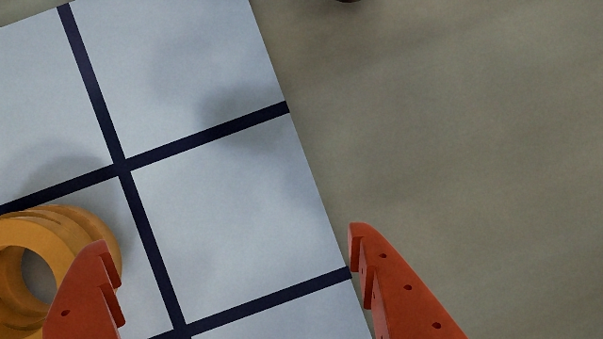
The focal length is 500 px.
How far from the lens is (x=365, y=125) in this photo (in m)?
0.173

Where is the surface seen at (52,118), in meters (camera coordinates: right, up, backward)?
(-0.086, 0.018, -0.171)

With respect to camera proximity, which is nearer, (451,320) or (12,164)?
(451,320)

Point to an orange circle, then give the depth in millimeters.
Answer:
[67,222], 155 millimeters

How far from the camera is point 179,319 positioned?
169mm

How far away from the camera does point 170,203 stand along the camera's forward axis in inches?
6.70

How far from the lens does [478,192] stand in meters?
0.173

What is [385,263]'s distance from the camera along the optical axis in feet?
0.344

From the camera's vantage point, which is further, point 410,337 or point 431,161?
point 431,161

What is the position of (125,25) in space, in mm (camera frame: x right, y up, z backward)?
(-61, 50, -171)

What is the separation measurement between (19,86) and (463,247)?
163mm

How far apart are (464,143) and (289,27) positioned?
0.073 metres

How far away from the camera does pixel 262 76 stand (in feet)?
0.561

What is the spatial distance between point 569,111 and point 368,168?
7.3cm

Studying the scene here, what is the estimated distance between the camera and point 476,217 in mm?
173

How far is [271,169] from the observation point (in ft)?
0.559

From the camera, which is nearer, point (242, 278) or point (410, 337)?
point (410, 337)

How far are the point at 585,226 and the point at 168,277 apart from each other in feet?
0.477
